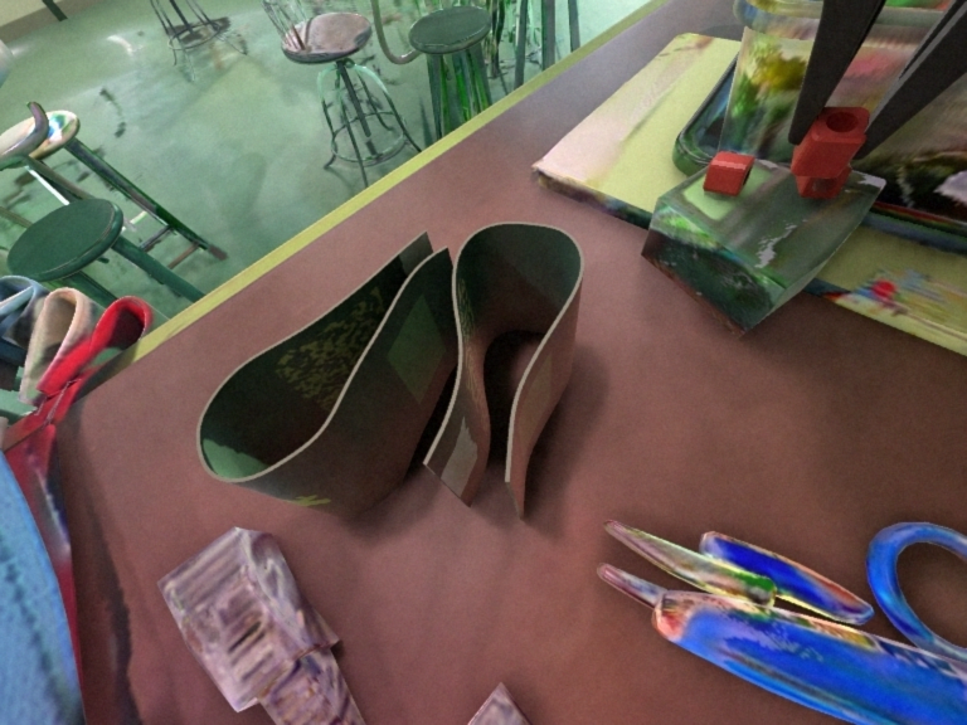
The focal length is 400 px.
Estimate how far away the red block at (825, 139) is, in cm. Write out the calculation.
Actual span ≈ 1.2 cm
Edges: (810, 128), (852, 157)
Span in pixels = sqrt((852 - 810)^2 + (157 - 128)^2) = 51 px
Depth = focal length * actual span / span in pixels = 400 * 1.2 / 51 = 9.4 cm
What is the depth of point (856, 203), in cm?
13.1
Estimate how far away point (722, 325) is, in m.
0.153
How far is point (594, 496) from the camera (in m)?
0.129
